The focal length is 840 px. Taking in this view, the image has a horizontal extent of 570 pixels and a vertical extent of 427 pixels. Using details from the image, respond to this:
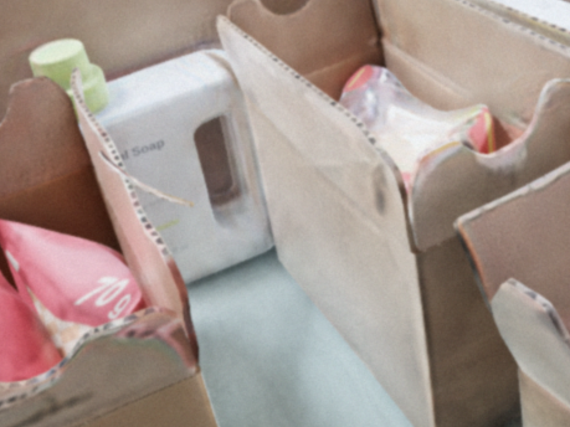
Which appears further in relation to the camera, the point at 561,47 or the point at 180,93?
the point at 180,93

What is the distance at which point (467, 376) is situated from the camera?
0.428m

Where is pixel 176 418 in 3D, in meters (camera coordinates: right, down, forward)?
(-0.044, 0.084, 0.341)

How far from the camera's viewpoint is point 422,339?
1.322ft

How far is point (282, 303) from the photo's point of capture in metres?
0.577

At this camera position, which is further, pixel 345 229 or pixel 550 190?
pixel 345 229

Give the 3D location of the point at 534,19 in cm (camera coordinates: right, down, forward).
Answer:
(12.4, -9.6, 41.8)

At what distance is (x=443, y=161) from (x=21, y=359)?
21.7 centimetres

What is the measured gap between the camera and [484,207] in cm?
32.1

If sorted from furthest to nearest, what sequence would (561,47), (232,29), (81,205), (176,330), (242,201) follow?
(242,201) → (81,205) → (232,29) → (561,47) → (176,330)

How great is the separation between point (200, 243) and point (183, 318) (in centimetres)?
27.5

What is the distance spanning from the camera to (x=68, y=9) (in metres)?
0.561

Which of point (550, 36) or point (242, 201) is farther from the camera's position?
point (242, 201)

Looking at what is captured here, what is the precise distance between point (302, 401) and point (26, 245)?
0.604 feet

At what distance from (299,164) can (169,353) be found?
184mm

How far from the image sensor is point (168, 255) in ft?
1.008

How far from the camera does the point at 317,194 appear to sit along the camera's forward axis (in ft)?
1.526

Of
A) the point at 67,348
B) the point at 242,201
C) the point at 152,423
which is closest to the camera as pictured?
the point at 152,423

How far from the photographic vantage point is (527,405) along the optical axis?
1.048 feet

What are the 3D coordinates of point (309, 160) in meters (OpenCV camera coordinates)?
(0.013, -0.029, 0.455)

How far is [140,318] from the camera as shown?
287 millimetres

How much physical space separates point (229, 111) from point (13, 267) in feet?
0.576

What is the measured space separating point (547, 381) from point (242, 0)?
319mm
